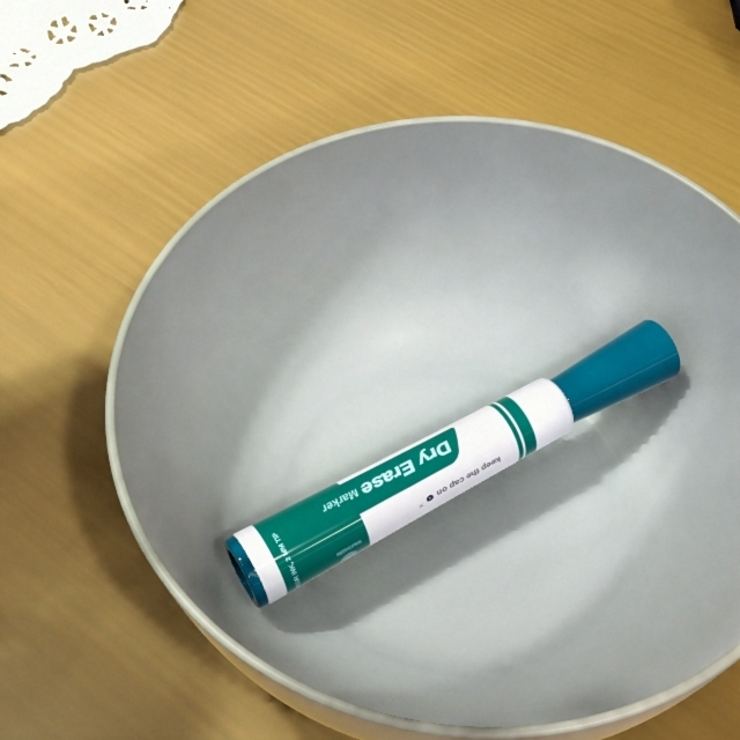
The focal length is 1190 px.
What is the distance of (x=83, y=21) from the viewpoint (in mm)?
447

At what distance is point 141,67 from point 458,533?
0.22 meters

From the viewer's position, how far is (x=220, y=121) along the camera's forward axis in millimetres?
419

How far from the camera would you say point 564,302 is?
349 millimetres

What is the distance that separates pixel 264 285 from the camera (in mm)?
334

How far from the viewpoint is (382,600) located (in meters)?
0.31

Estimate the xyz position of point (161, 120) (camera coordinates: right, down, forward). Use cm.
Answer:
(-7.4, -8.8, 41.9)

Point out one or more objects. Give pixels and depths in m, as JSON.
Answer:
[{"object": "marker", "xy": [313, 539], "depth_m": 0.289}]

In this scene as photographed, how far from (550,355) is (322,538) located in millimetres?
101

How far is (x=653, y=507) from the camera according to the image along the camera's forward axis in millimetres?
324

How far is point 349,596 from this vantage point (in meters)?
0.31

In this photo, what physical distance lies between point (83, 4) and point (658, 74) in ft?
0.71

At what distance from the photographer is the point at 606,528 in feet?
1.06

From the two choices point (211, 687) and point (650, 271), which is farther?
point (650, 271)

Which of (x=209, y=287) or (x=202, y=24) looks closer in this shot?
(x=209, y=287)

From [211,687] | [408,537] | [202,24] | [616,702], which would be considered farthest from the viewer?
[202,24]

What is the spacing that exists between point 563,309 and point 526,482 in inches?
2.13

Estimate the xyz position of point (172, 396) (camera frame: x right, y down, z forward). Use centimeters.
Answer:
(-5.1, 0.7, 30.9)
